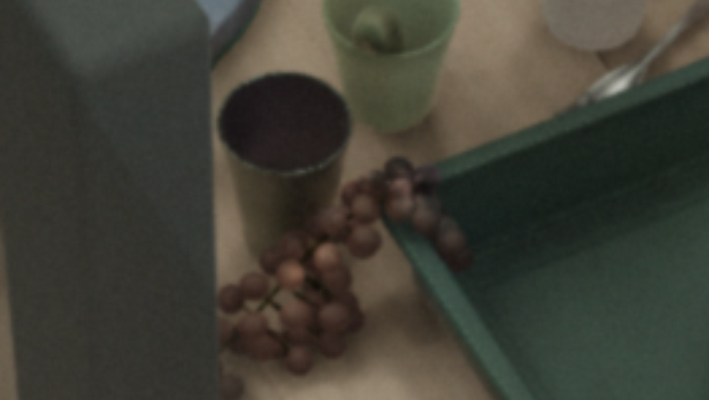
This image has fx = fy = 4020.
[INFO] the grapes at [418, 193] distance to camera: 2.23 meters.
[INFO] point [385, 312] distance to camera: 2.28 meters.
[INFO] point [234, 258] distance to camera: 2.31 meters.
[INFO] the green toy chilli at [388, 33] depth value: 2.27 meters.
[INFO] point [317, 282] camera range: 2.30 meters.
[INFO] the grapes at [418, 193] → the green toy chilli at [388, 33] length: 0.10 meters.
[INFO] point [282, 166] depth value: 2.31 meters.
